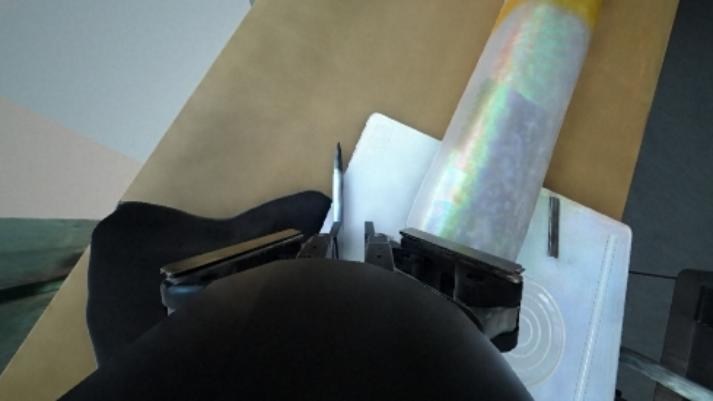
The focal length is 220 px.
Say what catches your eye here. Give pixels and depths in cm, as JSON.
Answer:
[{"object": "pen", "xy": [336, 200], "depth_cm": 18.0}, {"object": "white board", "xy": [572, 277], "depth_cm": 20.3}]

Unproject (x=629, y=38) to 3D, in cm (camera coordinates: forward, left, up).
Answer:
(27.5, -35.4, 21.0)

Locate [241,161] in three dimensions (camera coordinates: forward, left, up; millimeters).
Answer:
(198, 102, 35)

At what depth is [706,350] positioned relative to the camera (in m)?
0.19

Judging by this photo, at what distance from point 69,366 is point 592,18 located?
0.48 metres

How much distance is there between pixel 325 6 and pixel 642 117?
0.40 meters

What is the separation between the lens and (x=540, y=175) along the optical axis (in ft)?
0.47

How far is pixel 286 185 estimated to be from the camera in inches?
7.88

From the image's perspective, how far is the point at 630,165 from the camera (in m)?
0.25

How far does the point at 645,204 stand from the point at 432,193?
175.0cm

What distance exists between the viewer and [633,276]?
1049 mm

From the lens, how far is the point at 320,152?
0.680ft

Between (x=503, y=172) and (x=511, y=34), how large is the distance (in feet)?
0.39

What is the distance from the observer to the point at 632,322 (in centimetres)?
101.9

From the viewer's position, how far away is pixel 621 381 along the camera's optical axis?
97.9 cm

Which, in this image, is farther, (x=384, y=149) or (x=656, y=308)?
(x=656, y=308)

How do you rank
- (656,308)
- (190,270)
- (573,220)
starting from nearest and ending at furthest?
(190,270) < (573,220) < (656,308)

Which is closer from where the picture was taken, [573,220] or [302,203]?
[302,203]
